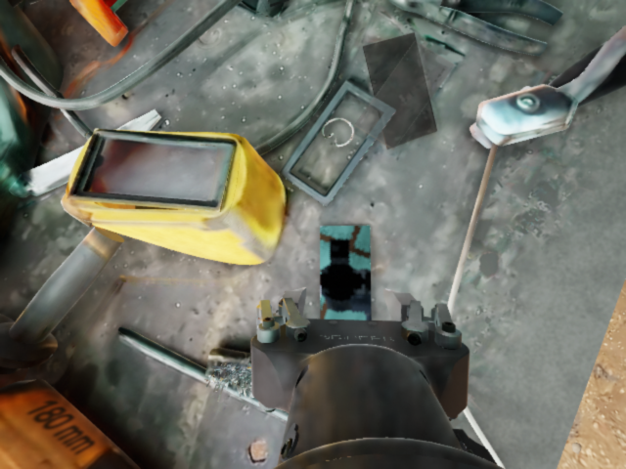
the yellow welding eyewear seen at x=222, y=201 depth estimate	20.1 centimeters
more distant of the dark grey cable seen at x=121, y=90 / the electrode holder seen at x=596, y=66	The dark grey cable
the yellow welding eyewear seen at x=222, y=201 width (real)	10.9 centimeters
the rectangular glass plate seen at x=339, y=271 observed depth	27.2 centimeters
